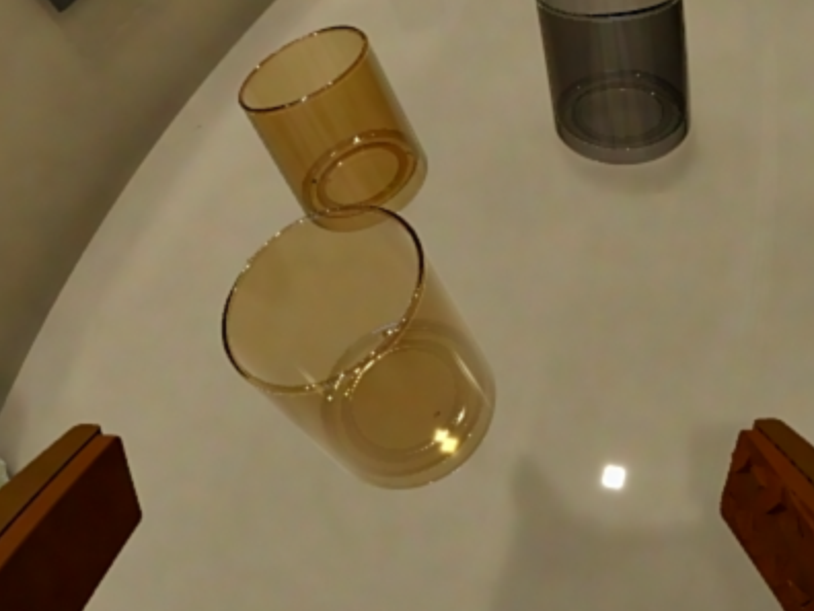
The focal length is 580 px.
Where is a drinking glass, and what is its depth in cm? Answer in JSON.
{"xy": [348, 385], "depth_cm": 15.9}
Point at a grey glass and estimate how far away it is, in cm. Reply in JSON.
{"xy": [627, 116], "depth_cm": 24.5}
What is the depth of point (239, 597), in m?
0.23
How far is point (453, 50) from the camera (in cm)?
37.1
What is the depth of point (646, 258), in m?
0.25
